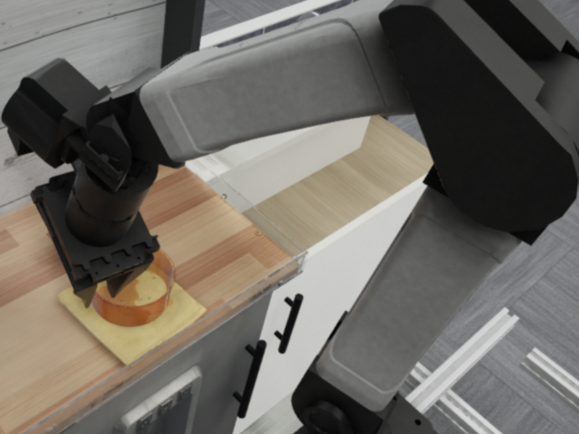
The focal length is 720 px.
### Measure the surface at (558, 264) to the surface at (408, 109), straight line.
1579 mm

### closer to camera: the surface at (408, 109) or the surface at (470, 365)?
the surface at (408, 109)

### The surface at (330, 405) and the surface at (411, 55): which is further from the camera?
the surface at (330, 405)

### Check whether the distance from the camera to the surface at (485, 117) exceeds 600 mm.
nope

### So which is further, the surface at (26, 248) or the surface at (558, 264)?
the surface at (558, 264)

### how far the surface at (485, 117) from the surface at (330, 405)
271 mm

